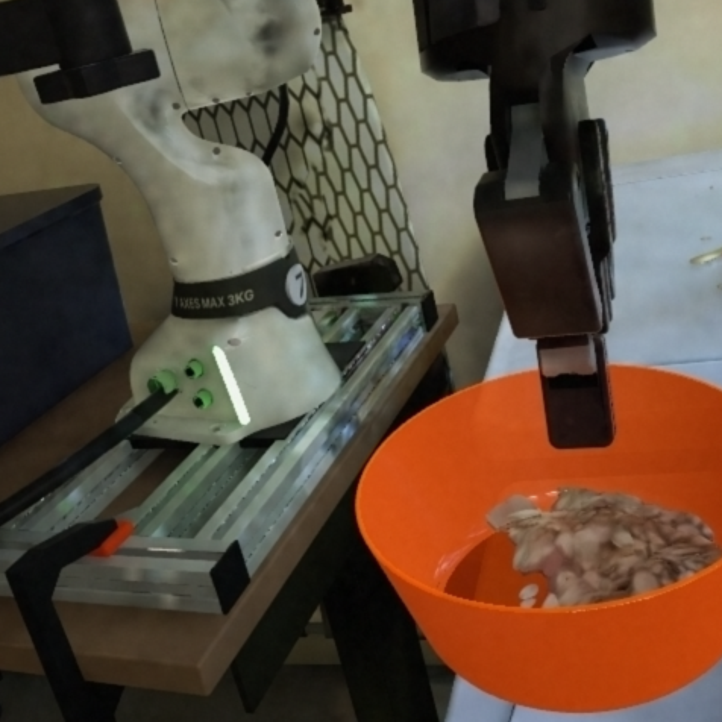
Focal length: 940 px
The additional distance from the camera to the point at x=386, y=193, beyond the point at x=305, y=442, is 1.7 ft.
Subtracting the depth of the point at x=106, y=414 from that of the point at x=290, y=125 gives 0.8 ft.
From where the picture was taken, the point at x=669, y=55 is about 4.0 ft away.
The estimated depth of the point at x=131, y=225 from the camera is 5.0 ft.
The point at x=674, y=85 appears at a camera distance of 4.0 ft.
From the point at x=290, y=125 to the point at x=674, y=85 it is 1.7 ft.
